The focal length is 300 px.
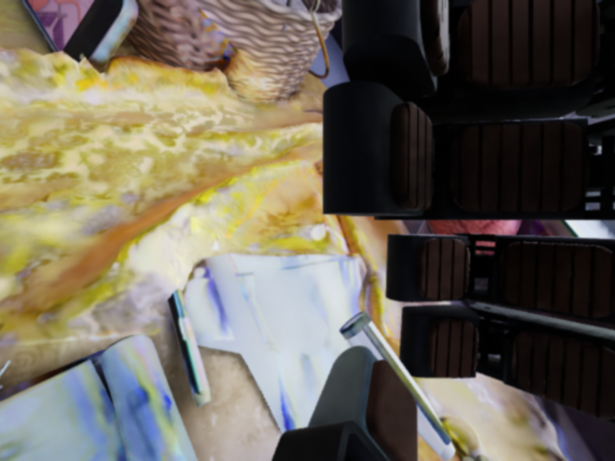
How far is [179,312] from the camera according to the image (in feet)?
0.570

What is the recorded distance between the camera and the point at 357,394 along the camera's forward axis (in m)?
0.067

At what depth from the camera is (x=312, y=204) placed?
0.849ft

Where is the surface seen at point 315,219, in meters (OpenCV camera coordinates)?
(0.008, -0.010, 0.254)

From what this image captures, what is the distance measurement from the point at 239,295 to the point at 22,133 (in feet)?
0.612

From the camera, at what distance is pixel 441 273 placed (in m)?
0.081

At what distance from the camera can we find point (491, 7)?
5.4 cm

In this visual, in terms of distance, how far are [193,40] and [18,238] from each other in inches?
8.35

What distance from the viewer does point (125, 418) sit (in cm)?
13.3

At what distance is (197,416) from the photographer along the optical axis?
159 mm

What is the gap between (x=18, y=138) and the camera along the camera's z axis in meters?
0.216

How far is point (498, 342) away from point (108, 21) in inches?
12.73

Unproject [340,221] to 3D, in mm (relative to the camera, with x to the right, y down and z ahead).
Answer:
(33, -9, 279)

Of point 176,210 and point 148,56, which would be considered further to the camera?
point 148,56

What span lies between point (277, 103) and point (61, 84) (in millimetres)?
192

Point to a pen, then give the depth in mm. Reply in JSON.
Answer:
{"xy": [198, 371], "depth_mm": 159}

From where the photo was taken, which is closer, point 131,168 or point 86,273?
point 86,273

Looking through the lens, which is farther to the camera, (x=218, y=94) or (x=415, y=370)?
(x=218, y=94)
